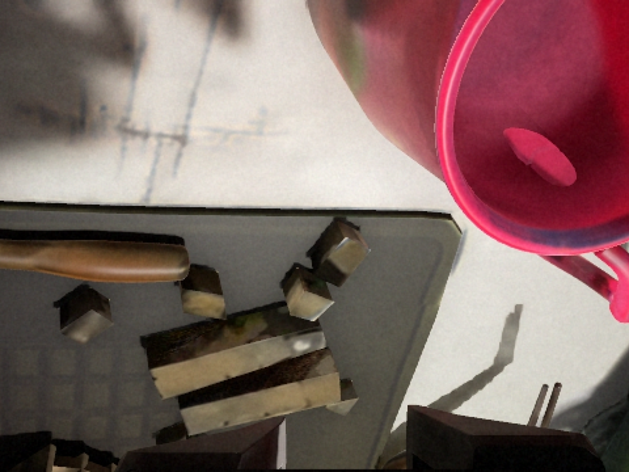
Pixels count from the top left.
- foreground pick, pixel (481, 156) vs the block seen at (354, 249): pixel (481, 156)
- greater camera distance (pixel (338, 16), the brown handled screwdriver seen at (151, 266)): brown handled screwdriver seen at (151, 266)
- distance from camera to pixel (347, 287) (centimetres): 36.7
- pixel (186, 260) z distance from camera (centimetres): 32.8
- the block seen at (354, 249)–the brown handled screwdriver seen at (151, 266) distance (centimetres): 7.7
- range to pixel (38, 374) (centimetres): 35.8
